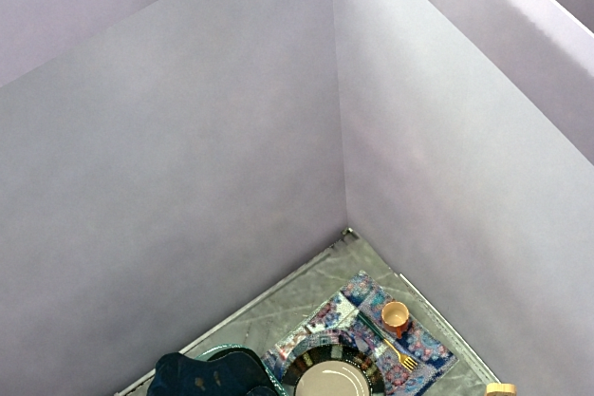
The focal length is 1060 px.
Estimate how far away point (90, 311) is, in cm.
205.0
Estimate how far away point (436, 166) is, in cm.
190.8
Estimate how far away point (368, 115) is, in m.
2.03
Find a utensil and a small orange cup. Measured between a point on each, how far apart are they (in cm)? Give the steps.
Utensil: pixel (404, 359), depth ~ 233.6 cm
Small orange cup: pixel (396, 319), depth ~ 238.4 cm
Gap across the image ~ 8.4 cm
Depth gap = 238.4 - 233.6 = 4.8 cm
Total distance = sqrt(gap across the image**2 + depth gap**2) = sqrt(8.4**2 + 4.8**2) = 9.7 cm
